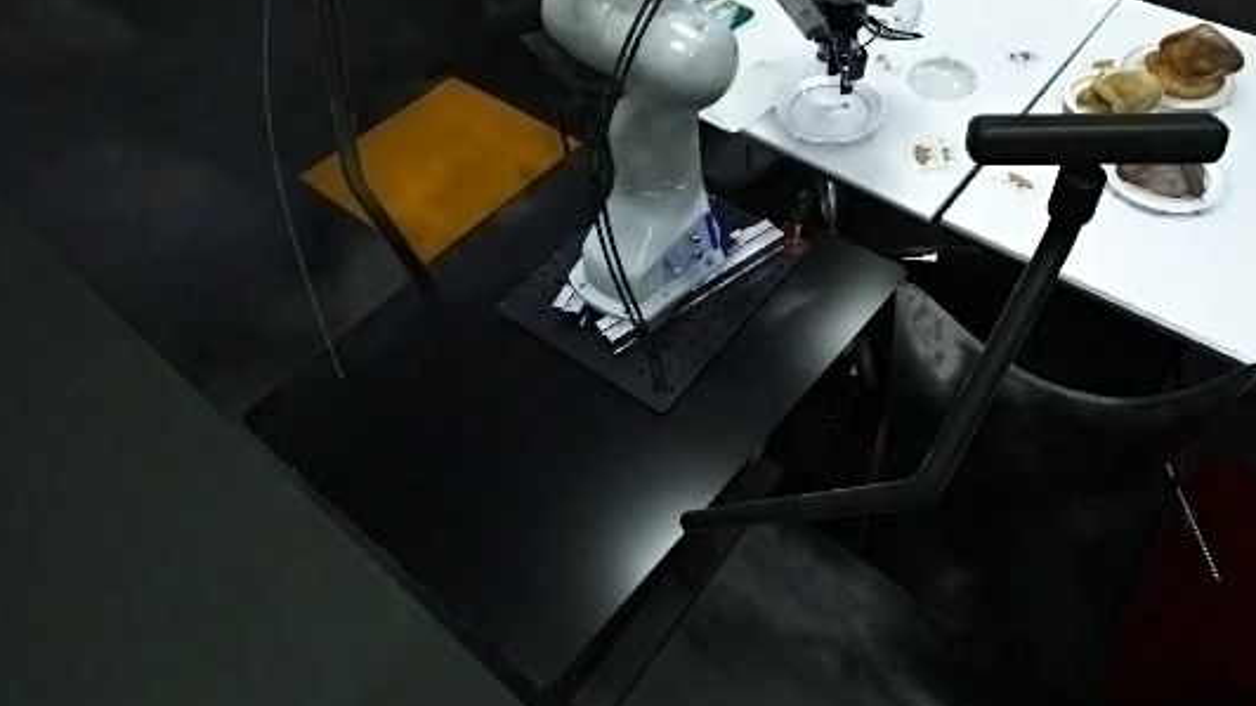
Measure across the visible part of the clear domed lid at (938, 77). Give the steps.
Real size ≈ 12.4 cm
Edge pixels: (906, 77), (976, 77)
Size in pixels = 976 - 906 = 70 px
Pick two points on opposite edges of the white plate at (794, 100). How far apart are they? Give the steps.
Real size ≈ 19.2 cm
Edge pixels: (774, 109), (885, 109)
Size in pixels = 885 - 774 = 111 px
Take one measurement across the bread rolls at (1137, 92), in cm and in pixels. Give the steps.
Real size ≈ 10.7 cm
Edge pixels: (1098, 92), (1163, 92)
Size in pixels = 1163 - 1098 = 65 px
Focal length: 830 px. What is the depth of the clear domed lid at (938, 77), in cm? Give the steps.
Depth = focal length × real size / size in pixels = 830 × 12.4 / 70 = 147.0 cm
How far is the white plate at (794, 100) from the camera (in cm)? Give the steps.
Depth = focal length × real size / size in pixels = 830 × 19.2 / 111 = 143.6 cm
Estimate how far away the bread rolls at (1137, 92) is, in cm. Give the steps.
Depth = focal length × real size / size in pixels = 830 × 10.7 / 65 = 136.6 cm
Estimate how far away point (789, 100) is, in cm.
146.3
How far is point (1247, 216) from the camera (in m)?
1.245
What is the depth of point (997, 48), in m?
1.552
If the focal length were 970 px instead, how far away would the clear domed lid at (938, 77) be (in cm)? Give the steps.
Depth = focal length × real size / size in pixels = 970 × 12.4 / 70 = 171.8 cm
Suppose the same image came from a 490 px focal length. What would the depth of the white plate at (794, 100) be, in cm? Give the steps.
Depth = focal length × real size / size in pixels = 490 × 19.2 / 111 = 84.8 cm
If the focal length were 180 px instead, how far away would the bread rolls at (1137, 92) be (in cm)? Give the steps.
Depth = focal length × real size / size in pixels = 180 × 10.7 / 65 = 29.6 cm
